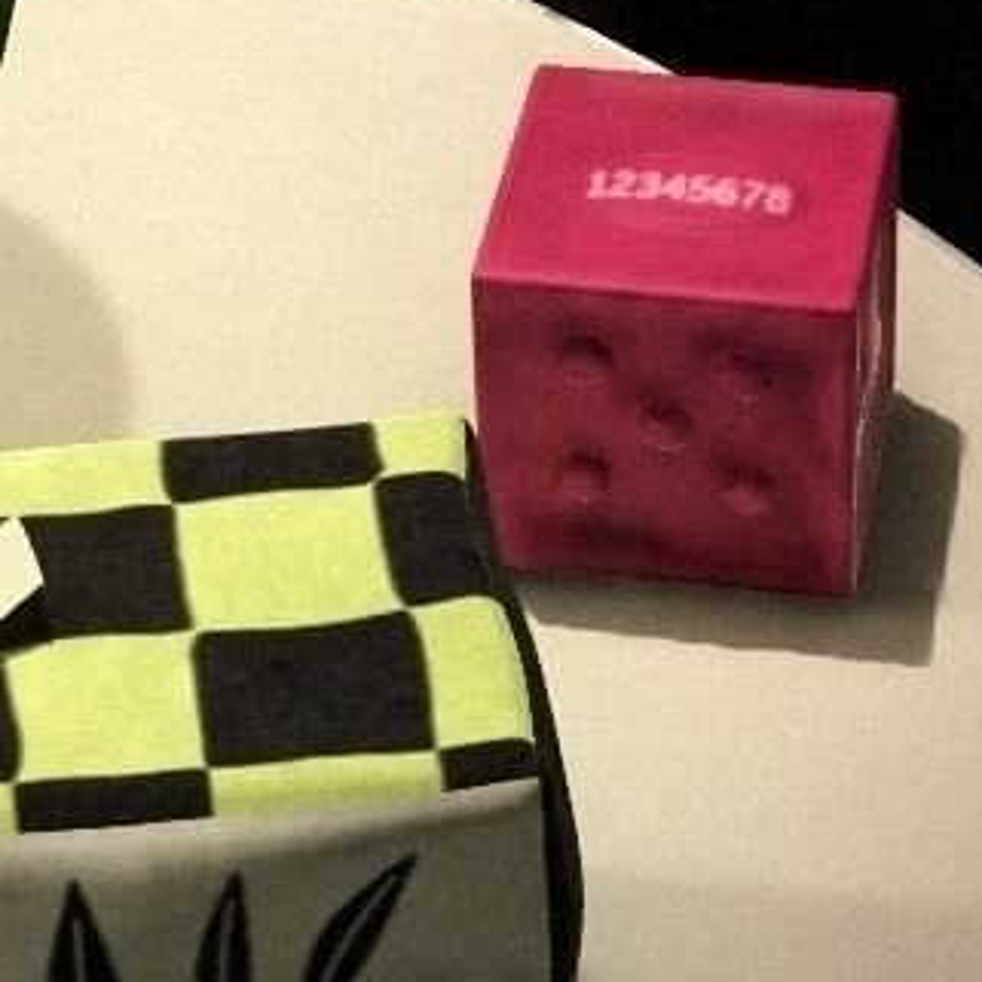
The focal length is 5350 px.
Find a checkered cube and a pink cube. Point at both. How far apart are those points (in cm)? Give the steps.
Checkered cube: pixel (182, 689), depth ~ 63.4 cm
Pink cube: pixel (683, 286), depth ~ 74.1 cm
Difference in the image plane ~ 8.5 cm
Depth difference = 74.1 - 63.4 = 10.7 cm
Total distance = sqrt(difference in the image plane**2 + depth difference**2) = sqrt(8.5**2 + 10.7**2) = 13.7 cm
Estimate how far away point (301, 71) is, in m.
0.88
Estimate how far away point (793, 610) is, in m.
0.77
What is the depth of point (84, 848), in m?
0.62
